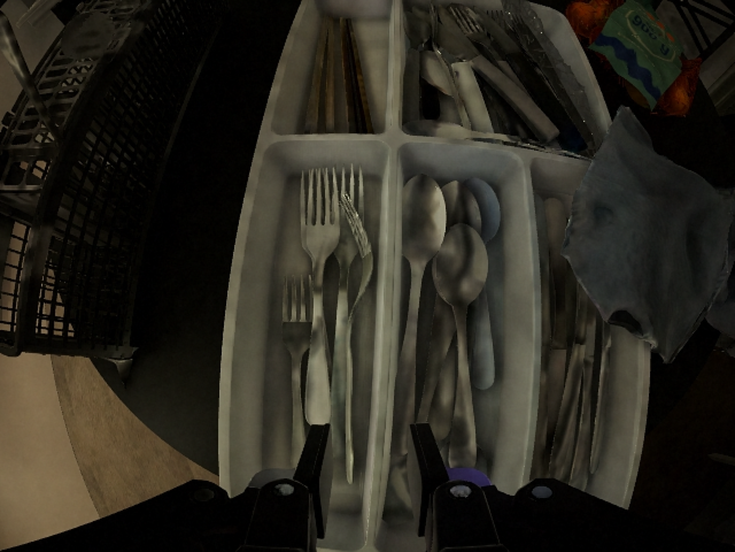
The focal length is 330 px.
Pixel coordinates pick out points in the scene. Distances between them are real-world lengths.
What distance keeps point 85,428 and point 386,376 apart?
153.0 cm

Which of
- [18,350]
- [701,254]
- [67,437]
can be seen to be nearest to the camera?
[18,350]

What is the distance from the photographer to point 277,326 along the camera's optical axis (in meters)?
0.23

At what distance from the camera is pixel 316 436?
0.309 ft

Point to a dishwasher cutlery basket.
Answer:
(129, 46)

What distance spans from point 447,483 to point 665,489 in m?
1.63

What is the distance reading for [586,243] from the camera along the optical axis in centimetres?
17.0

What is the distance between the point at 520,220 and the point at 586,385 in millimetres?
133

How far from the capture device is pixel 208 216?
25.0cm

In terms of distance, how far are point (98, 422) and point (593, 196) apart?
1.59m

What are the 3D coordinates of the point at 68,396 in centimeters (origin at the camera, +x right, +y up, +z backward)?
(-132.3, -53.1, -93.6)

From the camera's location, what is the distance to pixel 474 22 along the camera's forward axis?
0.820 feet

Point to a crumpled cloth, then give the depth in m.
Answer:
(639,258), 0.160 m

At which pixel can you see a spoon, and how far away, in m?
[469, 267], 0.202 m

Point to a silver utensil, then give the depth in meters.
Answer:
(319,383), 0.209 meters

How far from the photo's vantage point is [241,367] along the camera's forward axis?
19.0 cm

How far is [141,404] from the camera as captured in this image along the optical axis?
0.724 feet

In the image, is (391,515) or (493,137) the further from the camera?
(493,137)

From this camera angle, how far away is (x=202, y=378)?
223 millimetres

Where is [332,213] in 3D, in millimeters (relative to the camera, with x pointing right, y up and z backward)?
(-26, 46, -234)

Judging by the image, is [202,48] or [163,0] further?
[202,48]

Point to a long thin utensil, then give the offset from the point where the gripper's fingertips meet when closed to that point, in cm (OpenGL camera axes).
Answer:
(316,73), offset (-4.9, 25.1, -15.7)
